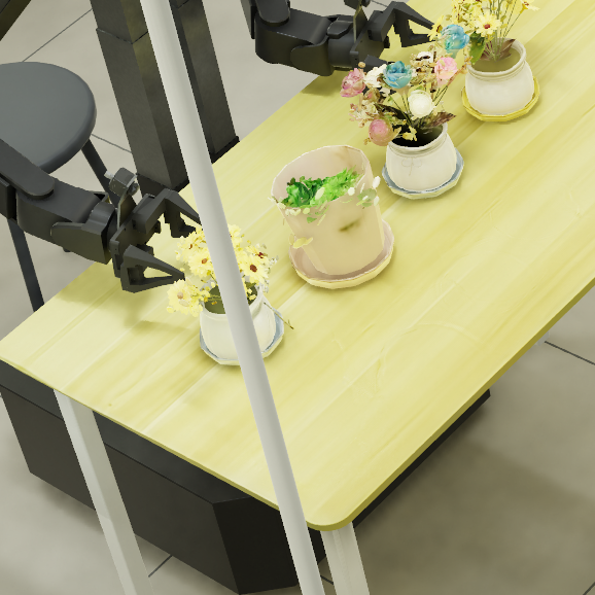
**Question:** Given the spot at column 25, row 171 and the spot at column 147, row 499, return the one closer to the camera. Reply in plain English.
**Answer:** The spot at column 25, row 171 is the nearer one.

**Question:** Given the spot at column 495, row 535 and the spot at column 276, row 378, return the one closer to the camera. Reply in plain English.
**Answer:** The spot at column 276, row 378 is the nearer one.

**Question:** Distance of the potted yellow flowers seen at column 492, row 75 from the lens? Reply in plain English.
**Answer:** I'd say 3.23 metres.

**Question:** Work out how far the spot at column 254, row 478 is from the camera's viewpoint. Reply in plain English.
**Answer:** Looks like 2.86 metres.

